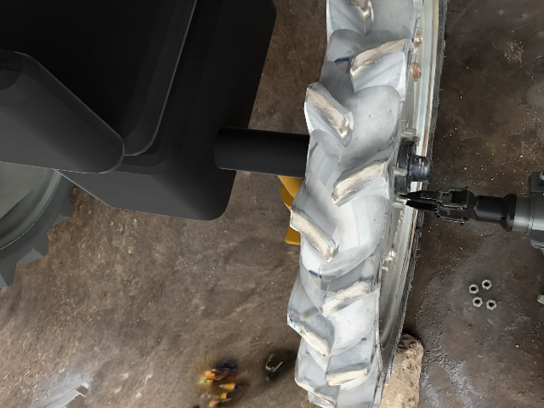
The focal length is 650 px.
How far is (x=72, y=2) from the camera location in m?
1.032

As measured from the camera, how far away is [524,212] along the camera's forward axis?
1.136 m

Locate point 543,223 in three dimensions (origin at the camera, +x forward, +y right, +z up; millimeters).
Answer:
(1124, 468, -34)

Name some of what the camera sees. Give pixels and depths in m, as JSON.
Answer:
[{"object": "black wheel hub", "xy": [405, 157], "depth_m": 1.137}]

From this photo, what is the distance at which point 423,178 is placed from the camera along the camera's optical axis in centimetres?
115.9

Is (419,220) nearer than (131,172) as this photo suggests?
No

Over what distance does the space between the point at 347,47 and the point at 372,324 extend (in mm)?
374

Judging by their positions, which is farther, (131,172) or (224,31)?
(224,31)

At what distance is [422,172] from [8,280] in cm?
105.7

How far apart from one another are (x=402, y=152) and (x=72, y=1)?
60.0 cm

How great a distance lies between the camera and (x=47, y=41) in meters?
1.018

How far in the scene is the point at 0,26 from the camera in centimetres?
105.6

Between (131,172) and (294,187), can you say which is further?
(294,187)

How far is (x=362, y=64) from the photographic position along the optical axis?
0.770 m

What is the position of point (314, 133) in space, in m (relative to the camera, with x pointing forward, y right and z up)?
(0.829, 0.055, 0.089)

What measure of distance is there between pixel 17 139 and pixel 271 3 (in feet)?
2.593

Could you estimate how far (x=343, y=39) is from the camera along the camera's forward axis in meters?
0.831

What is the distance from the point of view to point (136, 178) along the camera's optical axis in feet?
3.851
